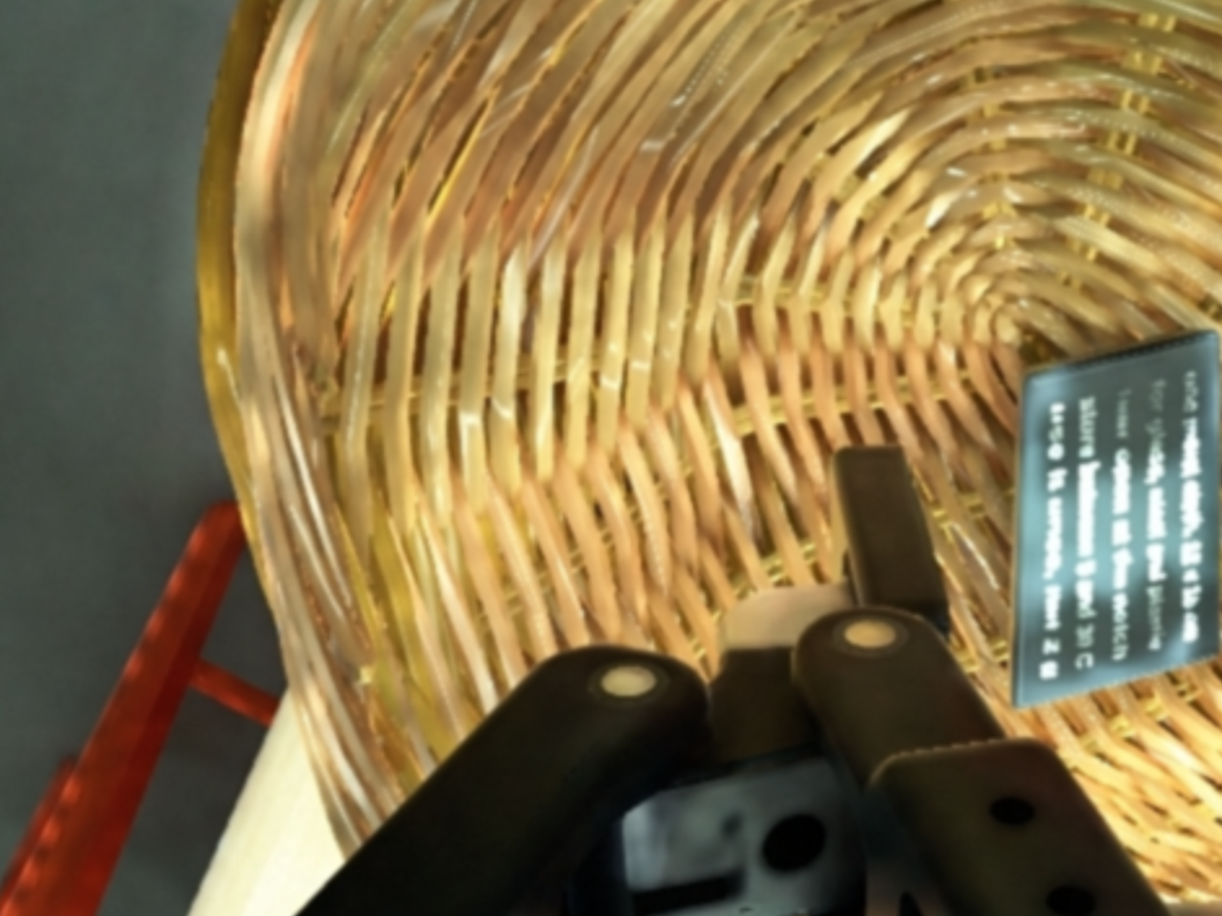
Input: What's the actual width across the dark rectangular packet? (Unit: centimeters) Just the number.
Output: 2.2
